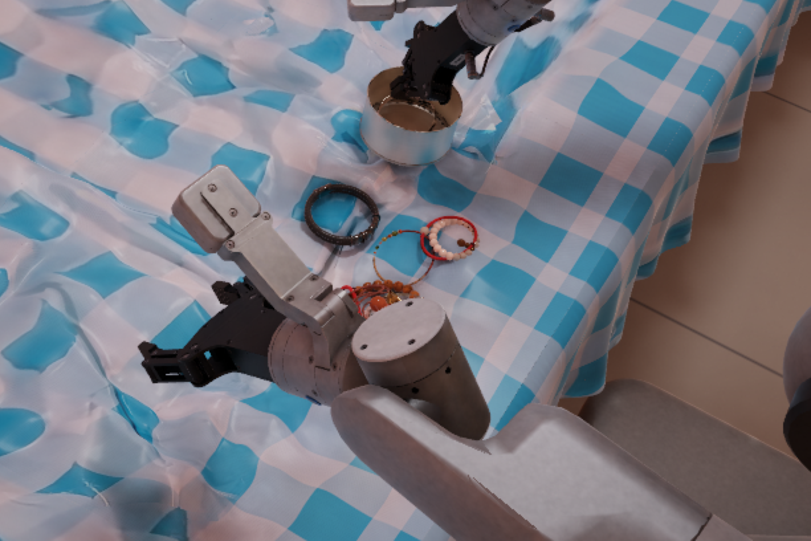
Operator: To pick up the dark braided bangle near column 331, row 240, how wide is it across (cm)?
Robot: 7.5
